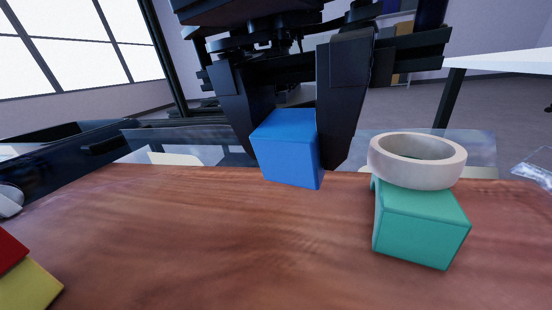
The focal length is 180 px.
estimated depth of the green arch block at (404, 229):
7.8cm
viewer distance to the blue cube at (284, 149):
7.4cm
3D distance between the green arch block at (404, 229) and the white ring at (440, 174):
2.9cm
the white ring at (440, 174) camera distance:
7.8cm
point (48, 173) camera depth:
18.4cm
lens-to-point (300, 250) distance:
9.8cm
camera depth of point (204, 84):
9.4cm
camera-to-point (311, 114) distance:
8.1cm
